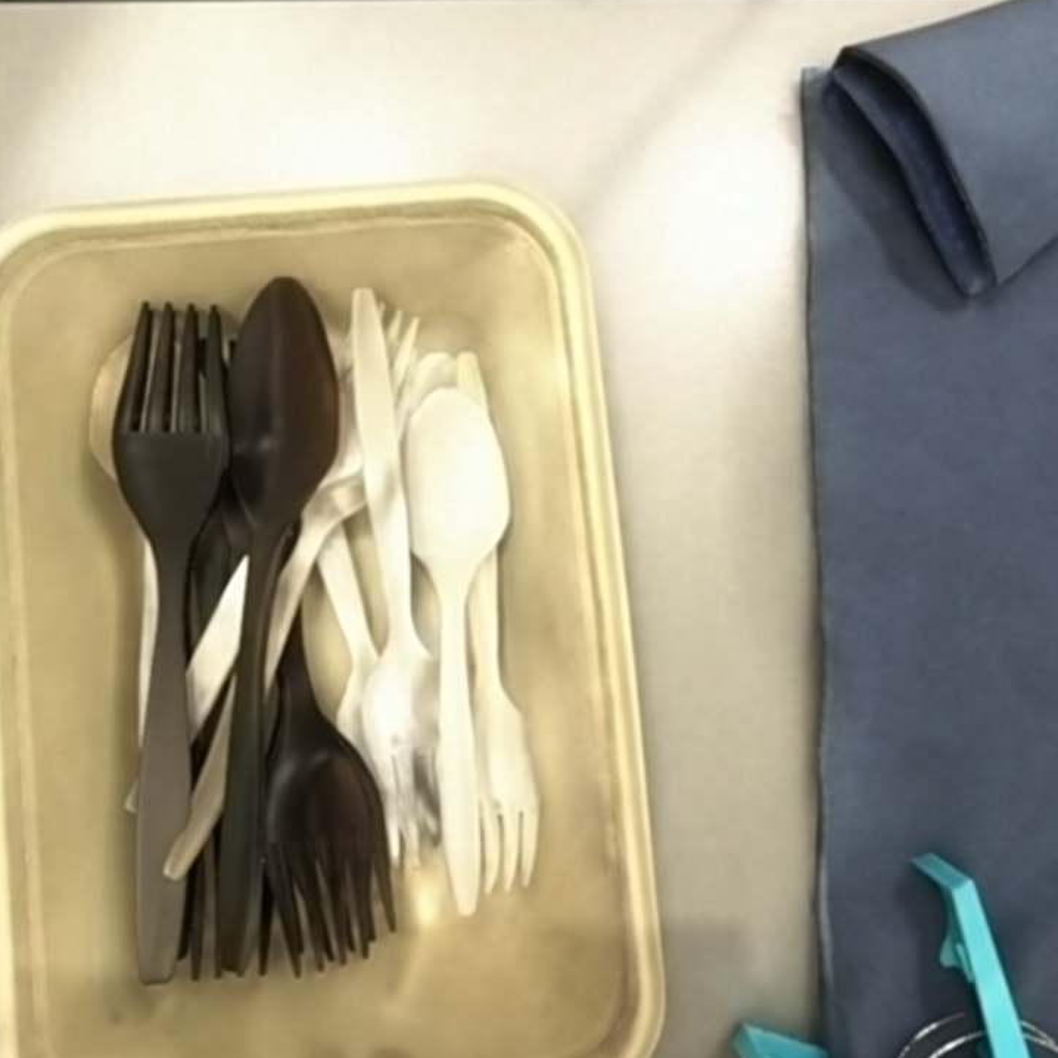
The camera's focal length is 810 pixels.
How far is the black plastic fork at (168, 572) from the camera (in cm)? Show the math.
Actual size ≈ 17.6 cm
Edge pixels: (168, 302), (168, 982)
Size in pixels = 982 − 302 = 680 px
Depth = focal length × actual size ÷ size in pixels = 810 × 17.6 ÷ 680 = 21.0 cm
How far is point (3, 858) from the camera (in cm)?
18.3
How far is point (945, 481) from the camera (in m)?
0.244
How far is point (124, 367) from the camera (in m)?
0.227
